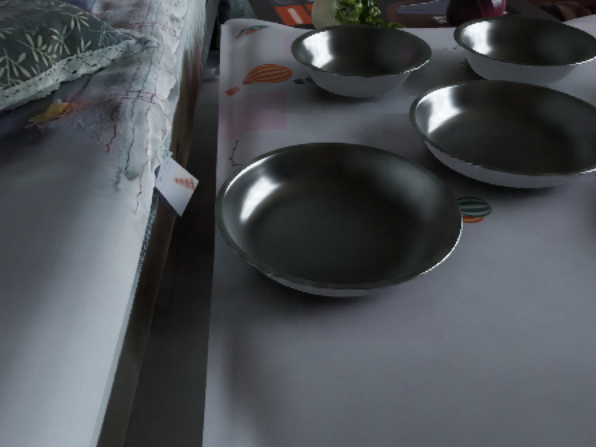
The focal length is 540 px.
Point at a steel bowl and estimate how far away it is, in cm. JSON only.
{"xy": [326, 48], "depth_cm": 68.1}
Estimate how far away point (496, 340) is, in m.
0.354
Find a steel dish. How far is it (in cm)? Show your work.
Location: (367, 232)
Edge pixels: (216, 219), (462, 219)
Size in the image = 462 - 216 = 246 px
Real size ≈ 18.3 cm
Depth = focal length · real size / size in the image = 540 · 18.3 / 246 = 40.2 cm
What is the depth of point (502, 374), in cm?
33.9
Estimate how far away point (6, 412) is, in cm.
25.0
